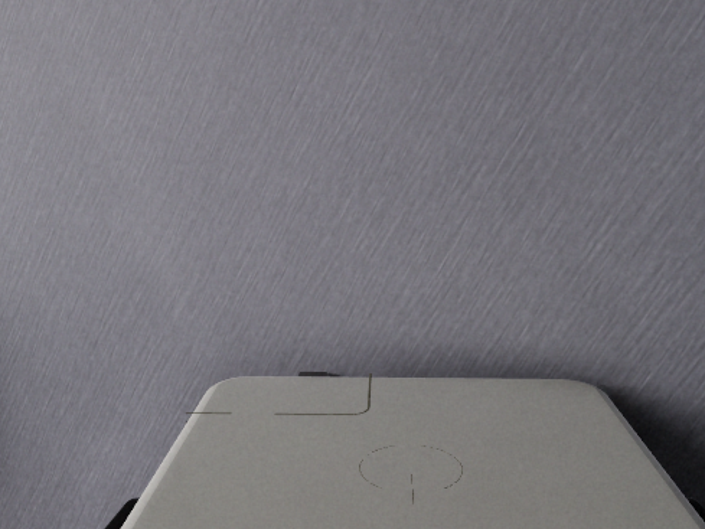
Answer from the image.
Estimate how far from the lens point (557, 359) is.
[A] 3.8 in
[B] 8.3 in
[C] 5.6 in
[C] 5.6 in
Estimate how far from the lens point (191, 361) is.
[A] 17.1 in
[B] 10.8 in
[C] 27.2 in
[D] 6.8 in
[D] 6.8 in
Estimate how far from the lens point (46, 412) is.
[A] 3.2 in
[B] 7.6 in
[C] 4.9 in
[B] 7.6 in
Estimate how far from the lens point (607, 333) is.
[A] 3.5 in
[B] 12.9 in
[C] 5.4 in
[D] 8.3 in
[C] 5.4 in
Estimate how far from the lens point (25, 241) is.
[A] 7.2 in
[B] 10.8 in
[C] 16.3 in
[A] 7.2 in
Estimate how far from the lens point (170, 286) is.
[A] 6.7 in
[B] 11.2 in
[A] 6.7 in
